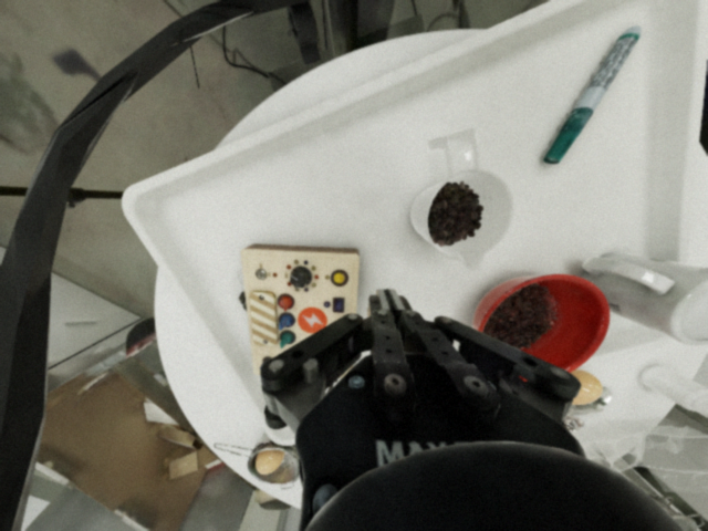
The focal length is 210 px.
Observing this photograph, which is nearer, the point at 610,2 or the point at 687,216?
the point at 610,2

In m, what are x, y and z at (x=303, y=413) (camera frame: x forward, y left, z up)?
(0.071, 0.017, -0.050)

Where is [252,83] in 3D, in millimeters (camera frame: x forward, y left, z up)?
(846, 412, 740)

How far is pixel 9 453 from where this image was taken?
29 mm

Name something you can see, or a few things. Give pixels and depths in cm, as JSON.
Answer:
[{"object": "measuring cup", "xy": [492, 221], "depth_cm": 21.9}, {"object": "small white bottle", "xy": [675, 381], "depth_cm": 32.2}, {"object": "red bowl", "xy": [589, 331], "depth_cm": 27.4}]

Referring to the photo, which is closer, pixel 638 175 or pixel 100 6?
pixel 638 175

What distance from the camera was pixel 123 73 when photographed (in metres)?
0.055

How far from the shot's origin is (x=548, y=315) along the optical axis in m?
0.300

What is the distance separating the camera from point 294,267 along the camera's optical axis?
0.875 ft

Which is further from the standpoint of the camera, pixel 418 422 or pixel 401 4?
pixel 401 4

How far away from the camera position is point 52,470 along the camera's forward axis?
424 mm

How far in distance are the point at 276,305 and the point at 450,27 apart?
1.190 m

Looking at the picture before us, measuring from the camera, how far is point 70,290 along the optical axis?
1.059 metres

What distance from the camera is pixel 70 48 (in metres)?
0.815

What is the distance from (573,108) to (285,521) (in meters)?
1.443

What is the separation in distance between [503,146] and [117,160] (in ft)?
4.746

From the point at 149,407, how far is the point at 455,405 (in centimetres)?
86.3

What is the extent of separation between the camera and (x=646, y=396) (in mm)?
373
